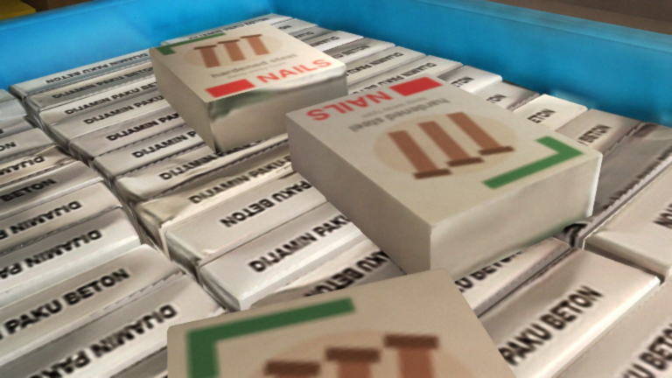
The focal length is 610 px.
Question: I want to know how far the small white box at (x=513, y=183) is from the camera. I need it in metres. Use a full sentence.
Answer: In camera coordinates, the small white box at (x=513, y=183) has a depth of 0.181 metres.

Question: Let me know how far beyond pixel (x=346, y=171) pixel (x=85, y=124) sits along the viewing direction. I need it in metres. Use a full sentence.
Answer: The distance from the camera to pixel (x=85, y=124) exceeds that to pixel (x=346, y=171) by 0.094 metres.

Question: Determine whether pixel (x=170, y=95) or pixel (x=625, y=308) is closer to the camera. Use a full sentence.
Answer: Comparing pixel (x=170, y=95) and pixel (x=625, y=308), the smaller distance from the camera belongs to pixel (x=625, y=308).

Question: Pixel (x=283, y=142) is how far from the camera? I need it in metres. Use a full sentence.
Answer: The estimated depth of pixel (x=283, y=142) from the camera is 0.267 metres.

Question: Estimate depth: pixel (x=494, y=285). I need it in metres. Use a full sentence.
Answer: The estimated depth of pixel (x=494, y=285) from the camera is 0.179 metres.

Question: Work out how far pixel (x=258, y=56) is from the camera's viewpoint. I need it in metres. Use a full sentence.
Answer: In this image, the depth of pixel (x=258, y=56) is roughly 0.294 metres.

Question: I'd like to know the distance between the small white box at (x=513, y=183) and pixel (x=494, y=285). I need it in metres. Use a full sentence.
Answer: In the real scene, the small white box at (x=513, y=183) and pixel (x=494, y=285) are separated by 0.031 metres, point to point.

